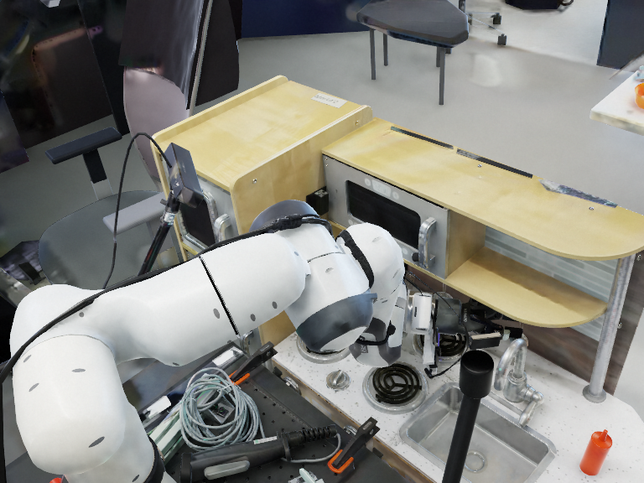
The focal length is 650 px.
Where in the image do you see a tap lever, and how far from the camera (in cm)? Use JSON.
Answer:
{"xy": [535, 395], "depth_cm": 123.9}

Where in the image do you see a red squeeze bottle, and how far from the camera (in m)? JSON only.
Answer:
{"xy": [597, 453], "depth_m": 1.112}

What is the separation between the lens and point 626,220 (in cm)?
105.0

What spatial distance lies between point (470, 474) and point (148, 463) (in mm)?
677

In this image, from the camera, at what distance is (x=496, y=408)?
1284 millimetres

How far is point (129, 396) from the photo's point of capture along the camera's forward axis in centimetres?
120.5

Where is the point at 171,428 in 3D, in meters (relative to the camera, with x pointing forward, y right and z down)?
(1.079, -0.252, 0.313)

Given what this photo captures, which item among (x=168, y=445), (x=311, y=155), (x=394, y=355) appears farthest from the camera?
(x=311, y=155)

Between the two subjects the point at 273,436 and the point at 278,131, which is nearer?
the point at 273,436

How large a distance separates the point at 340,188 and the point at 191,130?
0.350 m

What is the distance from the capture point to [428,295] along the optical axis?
1285 millimetres

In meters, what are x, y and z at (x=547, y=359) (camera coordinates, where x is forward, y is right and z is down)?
(1.370, 0.480, 0.250)

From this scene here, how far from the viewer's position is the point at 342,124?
1.331m

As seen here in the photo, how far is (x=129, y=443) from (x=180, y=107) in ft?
4.334

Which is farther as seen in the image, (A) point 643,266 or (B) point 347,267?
(A) point 643,266

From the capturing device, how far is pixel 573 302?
1.157m

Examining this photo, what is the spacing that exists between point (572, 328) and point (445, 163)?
1.311 ft

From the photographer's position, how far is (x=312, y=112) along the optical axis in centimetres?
140.4

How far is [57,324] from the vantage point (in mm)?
728

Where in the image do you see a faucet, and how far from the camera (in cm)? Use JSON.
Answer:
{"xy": [520, 347], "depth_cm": 116.2}
